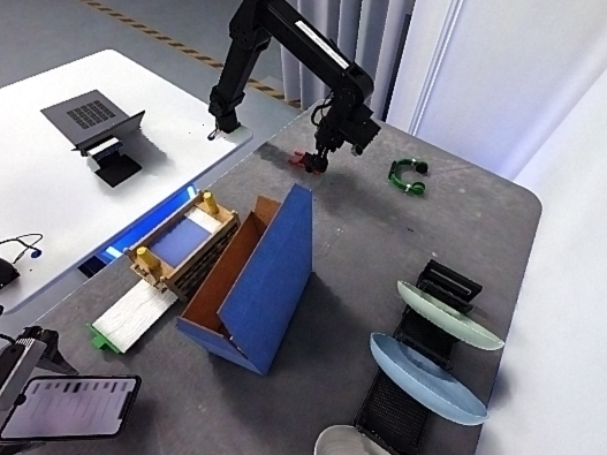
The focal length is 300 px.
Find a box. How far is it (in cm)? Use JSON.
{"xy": [256, 311], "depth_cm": 35.7}
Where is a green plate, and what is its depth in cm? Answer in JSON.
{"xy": [462, 325], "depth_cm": 43.8}
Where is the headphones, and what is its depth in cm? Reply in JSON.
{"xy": [419, 188], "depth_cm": 79.1}
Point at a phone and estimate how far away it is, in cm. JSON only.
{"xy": [70, 412], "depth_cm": 42.8}
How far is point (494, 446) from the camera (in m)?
0.459
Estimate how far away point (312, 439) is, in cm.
48.5
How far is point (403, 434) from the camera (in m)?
0.490
